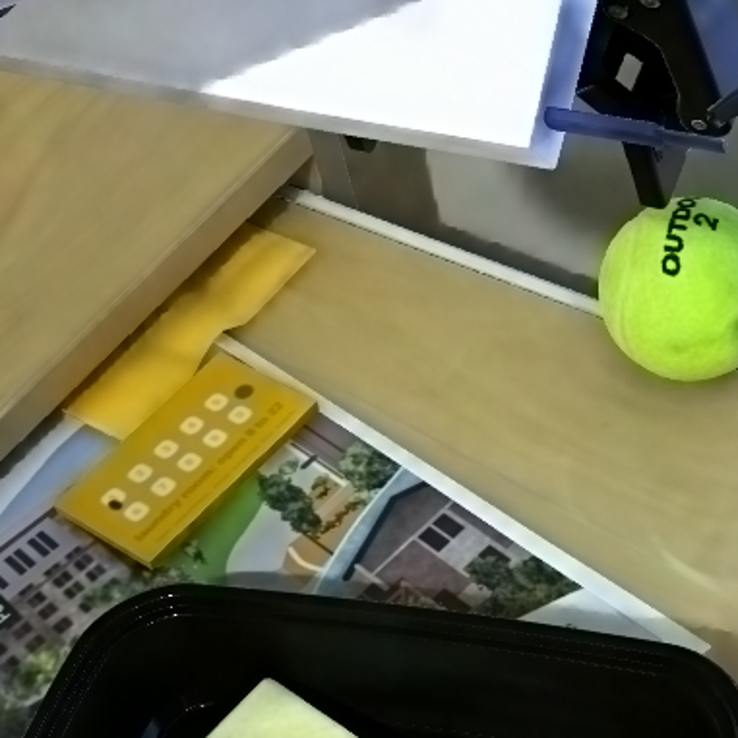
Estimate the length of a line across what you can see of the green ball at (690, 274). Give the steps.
True span: about 6.6 cm
Edge pixels: (690, 197), (690, 381)
Apparent span = 381 - 197 = 184 px
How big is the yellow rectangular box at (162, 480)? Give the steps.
True span: about 8.8 cm
Edge pixels: (101, 538), (270, 378)
Apparent span = sqrt((270 - 101)^2 + (538 - 378)^2) = 233 px
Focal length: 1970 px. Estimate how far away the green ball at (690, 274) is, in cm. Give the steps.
Distance from the camera = focal length * true span / apparent span = 1970 * 6.6 / 184 = 70.7 cm
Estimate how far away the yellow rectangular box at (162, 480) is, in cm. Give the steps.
Distance from the camera = focal length * true span / apparent span = 1970 * 8.8 / 233 = 74.4 cm
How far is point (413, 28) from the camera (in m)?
0.387
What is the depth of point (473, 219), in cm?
98.0
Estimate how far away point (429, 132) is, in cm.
38.4
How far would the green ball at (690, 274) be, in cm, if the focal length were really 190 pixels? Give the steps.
Distance from the camera = focal length * true span / apparent span = 190 * 6.6 / 184 = 6.8 cm
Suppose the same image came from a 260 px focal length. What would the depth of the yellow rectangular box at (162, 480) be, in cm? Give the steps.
Distance from the camera = focal length * true span / apparent span = 260 * 8.8 / 233 = 9.8 cm
